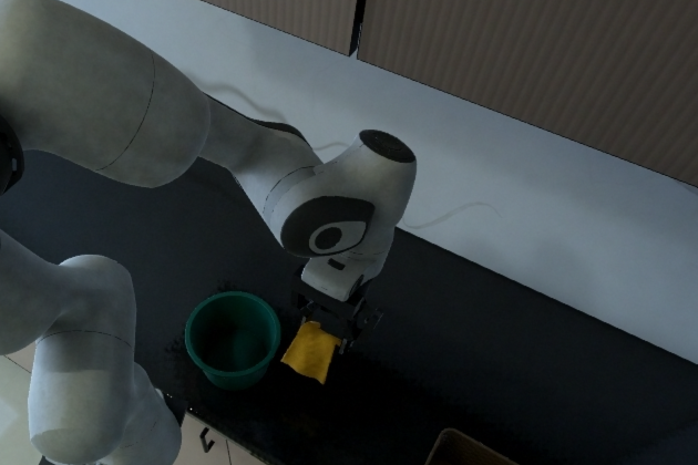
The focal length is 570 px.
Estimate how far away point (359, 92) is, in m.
1.017
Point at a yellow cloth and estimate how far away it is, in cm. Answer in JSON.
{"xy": [317, 359], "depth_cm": 86.8}
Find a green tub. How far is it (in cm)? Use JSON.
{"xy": [253, 330], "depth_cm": 107.1}
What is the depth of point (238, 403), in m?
1.010
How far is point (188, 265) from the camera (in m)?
1.166
